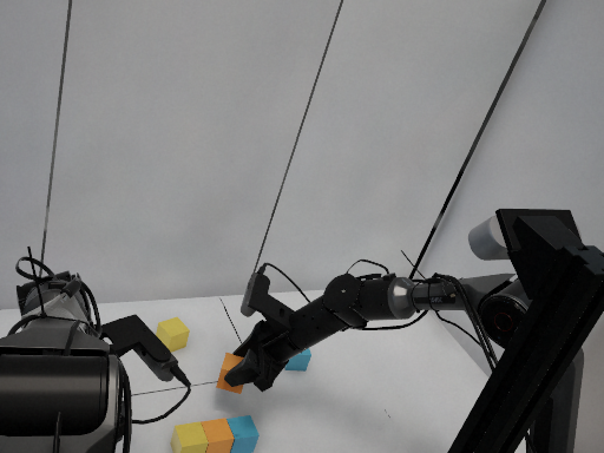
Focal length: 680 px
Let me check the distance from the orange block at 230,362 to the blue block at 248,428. ~10.3 centimeters
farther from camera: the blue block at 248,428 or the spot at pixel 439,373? The spot at pixel 439,373 is farther.
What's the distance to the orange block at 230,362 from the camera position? 105.7 centimeters, roughly.
